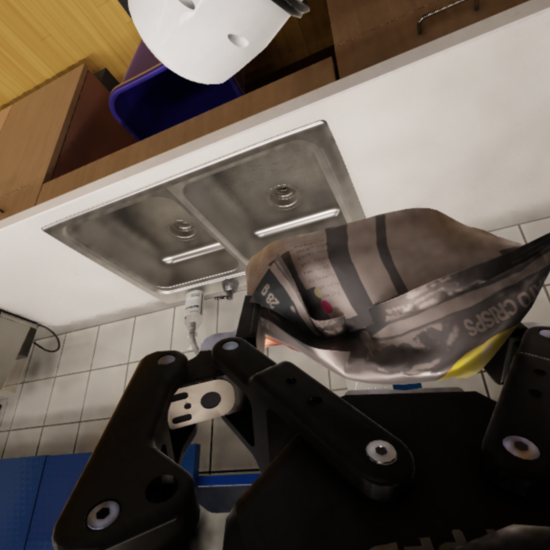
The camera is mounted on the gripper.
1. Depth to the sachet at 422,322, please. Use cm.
Around 12.2cm
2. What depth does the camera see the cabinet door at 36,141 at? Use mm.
Around 1311mm
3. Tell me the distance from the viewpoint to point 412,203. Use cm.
Around 100.5cm
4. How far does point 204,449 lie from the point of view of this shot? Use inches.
Around 46.9in
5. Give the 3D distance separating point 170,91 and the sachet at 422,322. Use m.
Around 1.544m
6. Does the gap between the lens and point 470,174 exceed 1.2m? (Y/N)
N
